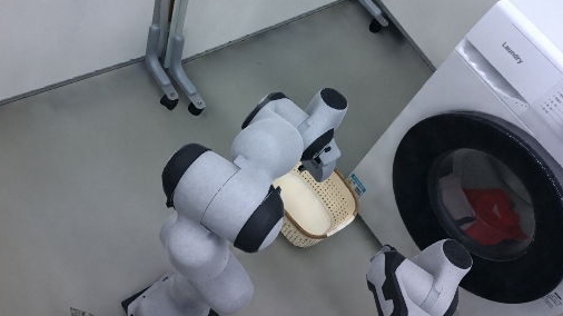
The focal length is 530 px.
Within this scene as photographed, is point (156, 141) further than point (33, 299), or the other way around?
point (156, 141)

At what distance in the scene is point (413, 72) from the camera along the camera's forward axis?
2.177 meters

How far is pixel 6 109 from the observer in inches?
61.94

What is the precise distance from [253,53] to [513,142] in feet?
3.619

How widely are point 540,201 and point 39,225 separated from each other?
124.9 cm

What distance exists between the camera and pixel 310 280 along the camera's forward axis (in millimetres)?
1588

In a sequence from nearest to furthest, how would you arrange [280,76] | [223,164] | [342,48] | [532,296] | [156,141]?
[223,164]
[532,296]
[156,141]
[280,76]
[342,48]

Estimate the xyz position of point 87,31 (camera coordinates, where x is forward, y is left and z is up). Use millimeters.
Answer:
(1473, 551, 359)

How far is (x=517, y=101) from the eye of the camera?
3.660 ft

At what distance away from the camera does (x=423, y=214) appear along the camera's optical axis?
4.702 feet

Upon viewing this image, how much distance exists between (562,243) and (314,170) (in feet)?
1.874

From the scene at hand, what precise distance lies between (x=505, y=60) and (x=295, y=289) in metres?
0.854

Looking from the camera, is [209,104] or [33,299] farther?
[209,104]

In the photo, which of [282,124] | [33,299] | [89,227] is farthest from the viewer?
[89,227]

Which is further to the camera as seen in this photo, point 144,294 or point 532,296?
point 144,294

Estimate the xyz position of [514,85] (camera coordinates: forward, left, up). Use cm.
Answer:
(110.7, -48.0, 15.0)

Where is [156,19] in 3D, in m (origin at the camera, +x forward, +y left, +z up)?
(1.603, 0.385, 0.426)

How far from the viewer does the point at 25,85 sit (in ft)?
4.933

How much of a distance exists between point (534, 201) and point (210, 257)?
70.9 cm

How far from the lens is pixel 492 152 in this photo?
1.186m

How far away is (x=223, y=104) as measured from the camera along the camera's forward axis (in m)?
1.820

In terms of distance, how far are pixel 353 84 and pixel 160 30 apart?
783 millimetres

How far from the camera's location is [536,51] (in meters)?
1.061
